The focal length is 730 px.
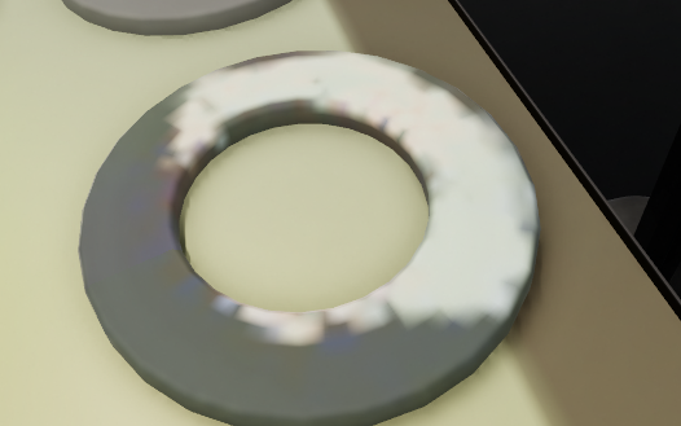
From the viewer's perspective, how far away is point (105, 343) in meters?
0.09

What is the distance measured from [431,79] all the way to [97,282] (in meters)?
0.05

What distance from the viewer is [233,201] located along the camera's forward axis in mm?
97

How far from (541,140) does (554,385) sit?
0.113ft

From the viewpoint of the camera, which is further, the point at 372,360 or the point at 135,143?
the point at 135,143

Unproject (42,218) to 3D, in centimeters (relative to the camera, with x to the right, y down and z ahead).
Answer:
(-4.1, 0.1, 9.7)

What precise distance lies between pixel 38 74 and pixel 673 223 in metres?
0.42

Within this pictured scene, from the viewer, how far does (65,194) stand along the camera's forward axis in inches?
3.90

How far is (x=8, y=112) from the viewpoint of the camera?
11.0cm

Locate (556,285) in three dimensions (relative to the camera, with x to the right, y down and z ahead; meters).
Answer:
(0.024, 0.008, 0.088)

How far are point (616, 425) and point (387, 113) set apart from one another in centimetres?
4.5

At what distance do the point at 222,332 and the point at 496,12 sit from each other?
128.7 cm

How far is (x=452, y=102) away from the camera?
101mm

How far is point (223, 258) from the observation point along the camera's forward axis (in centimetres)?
9.2

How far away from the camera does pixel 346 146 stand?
0.336 feet

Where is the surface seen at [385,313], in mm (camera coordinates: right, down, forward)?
(5, 11, 82)

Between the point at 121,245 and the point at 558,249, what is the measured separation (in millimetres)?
53

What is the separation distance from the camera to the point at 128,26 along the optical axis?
0.390ft

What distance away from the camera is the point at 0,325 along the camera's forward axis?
8.7 cm
